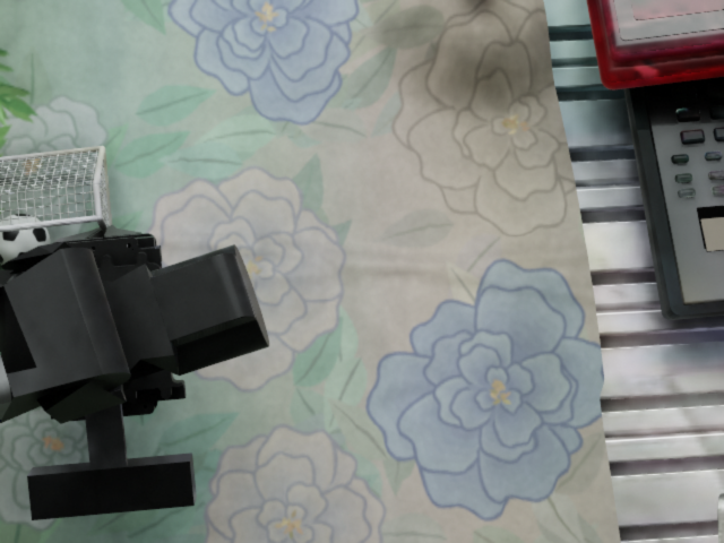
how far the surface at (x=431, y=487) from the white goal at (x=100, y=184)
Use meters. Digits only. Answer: 0.27
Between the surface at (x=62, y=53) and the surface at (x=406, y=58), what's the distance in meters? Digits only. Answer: 0.22
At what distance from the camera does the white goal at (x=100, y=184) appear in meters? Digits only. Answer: 1.39
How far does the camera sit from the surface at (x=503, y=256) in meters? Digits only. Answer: 1.46
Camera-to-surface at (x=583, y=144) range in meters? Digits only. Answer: 1.49
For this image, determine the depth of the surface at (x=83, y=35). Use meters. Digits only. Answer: 1.47
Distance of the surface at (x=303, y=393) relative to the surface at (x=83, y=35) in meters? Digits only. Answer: 0.27
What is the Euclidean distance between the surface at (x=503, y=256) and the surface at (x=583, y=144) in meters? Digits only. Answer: 0.09
